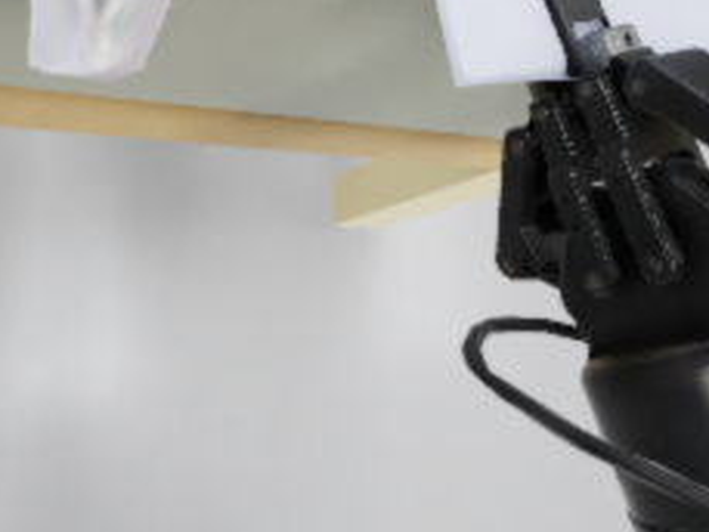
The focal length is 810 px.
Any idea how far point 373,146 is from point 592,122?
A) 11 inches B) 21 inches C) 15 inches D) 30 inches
A) 11 inches
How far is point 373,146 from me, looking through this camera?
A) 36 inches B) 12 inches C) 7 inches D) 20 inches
D) 20 inches
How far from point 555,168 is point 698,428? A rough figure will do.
4 inches
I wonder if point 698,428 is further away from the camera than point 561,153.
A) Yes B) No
B) No
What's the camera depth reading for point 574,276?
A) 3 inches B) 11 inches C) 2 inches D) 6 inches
B) 11 inches
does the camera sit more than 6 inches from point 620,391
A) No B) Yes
B) Yes
